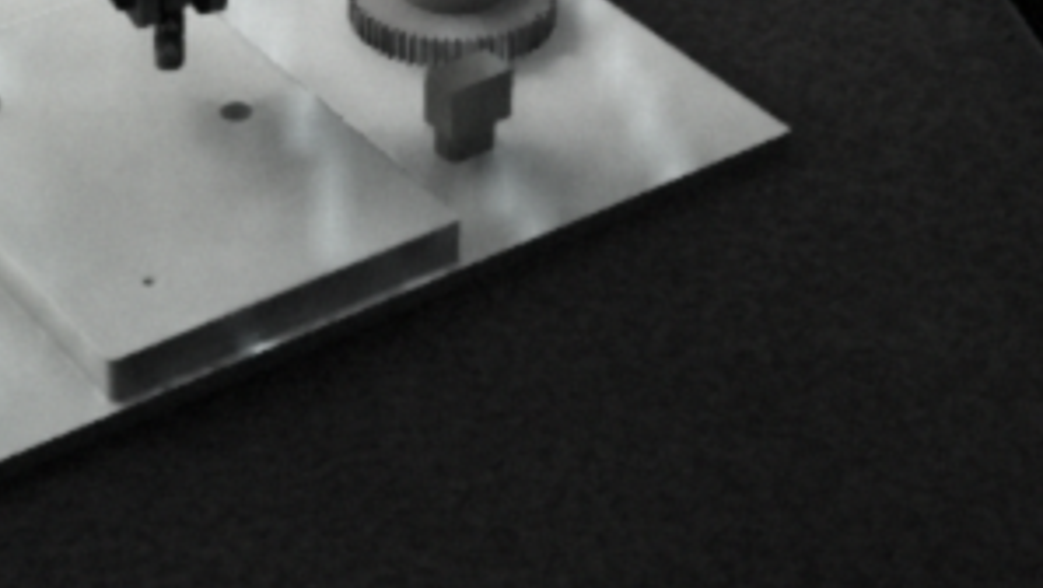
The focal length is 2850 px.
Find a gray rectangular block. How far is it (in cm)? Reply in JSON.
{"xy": [470, 124], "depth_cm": 77.3}
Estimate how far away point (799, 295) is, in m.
0.74
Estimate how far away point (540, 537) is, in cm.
66.2
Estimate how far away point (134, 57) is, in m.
0.80
